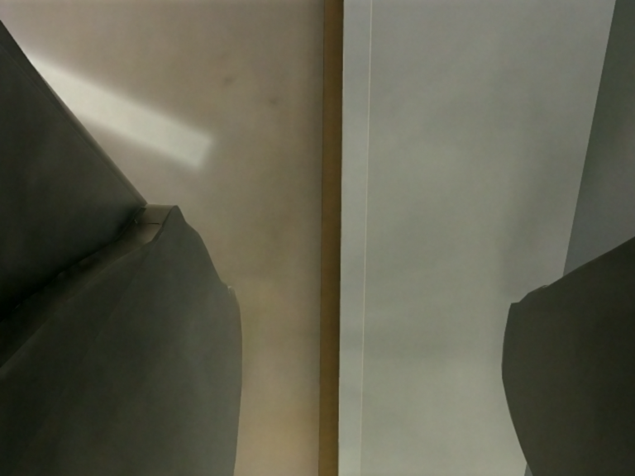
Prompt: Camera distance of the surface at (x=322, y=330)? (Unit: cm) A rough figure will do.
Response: About 10 centimetres.

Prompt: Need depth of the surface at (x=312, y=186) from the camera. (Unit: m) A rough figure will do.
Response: About 0.09 metres.

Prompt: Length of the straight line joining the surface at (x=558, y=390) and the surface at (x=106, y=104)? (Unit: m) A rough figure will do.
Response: About 0.06 metres.

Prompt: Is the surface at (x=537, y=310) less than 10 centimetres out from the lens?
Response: Yes.

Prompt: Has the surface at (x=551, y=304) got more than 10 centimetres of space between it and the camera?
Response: No.

